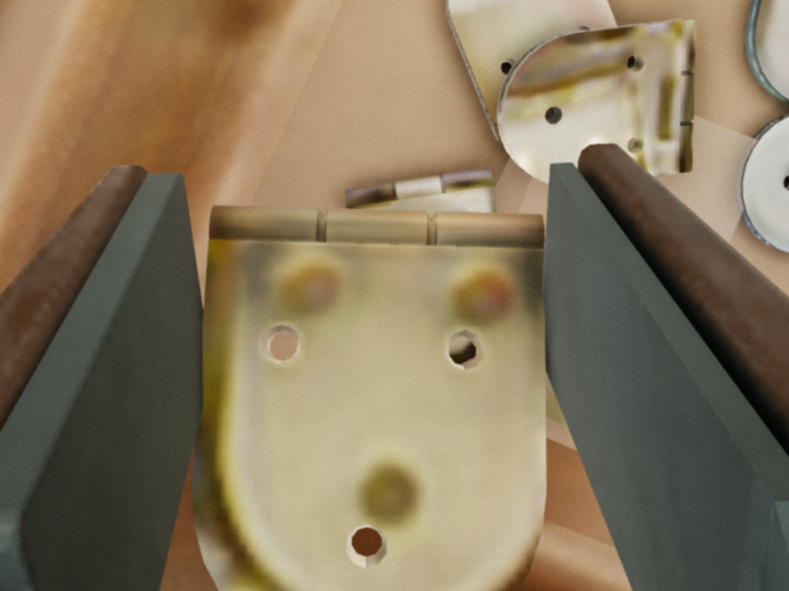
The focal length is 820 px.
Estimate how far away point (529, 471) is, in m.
0.076
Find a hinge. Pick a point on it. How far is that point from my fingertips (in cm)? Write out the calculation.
Where the fingertips would meet: pixel (369, 267), depth ≈ 7.8 cm
Hinge: pixel (334, 410), depth ≈ 7.7 cm
Ahead = object depth - fingertip depth = 7.7 - 7.8 = -0.1 cm
Right of the fingertips ≈ -0.3 cm
Down from the fingertips ≈ 1.3 cm
Straight-line distance = √(ahead² + right² + down²) = √((-0.1)² + (-0.3)² + 1.3²) = 1.3 cm
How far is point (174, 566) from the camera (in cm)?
15.4
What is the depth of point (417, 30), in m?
0.182
